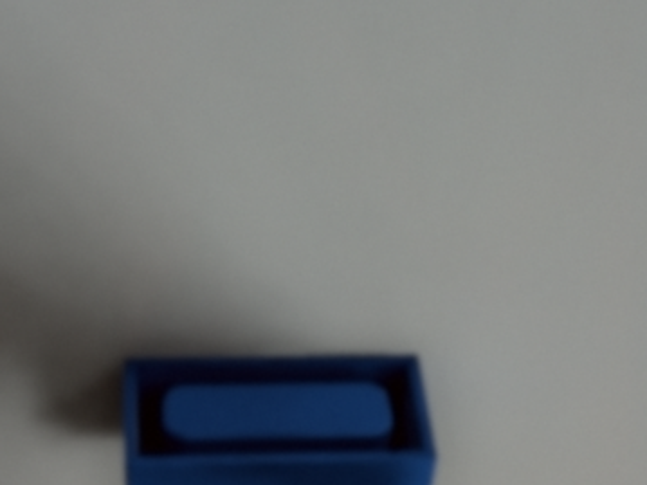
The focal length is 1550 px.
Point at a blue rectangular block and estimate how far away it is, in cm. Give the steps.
Pixel: (251, 473)
Opposite edges: (124, 444), (434, 439)
Span in the image = √((434 - 124)² + (444 - 439)²) = 310 px
True span ≈ 3.2 cm
Distance from the camera = focal length · true span / span in the image = 1550 · 3.2 / 310 = 16.0 cm
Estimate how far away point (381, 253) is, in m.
0.16
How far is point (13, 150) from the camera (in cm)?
14.6
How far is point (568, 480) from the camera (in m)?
0.18
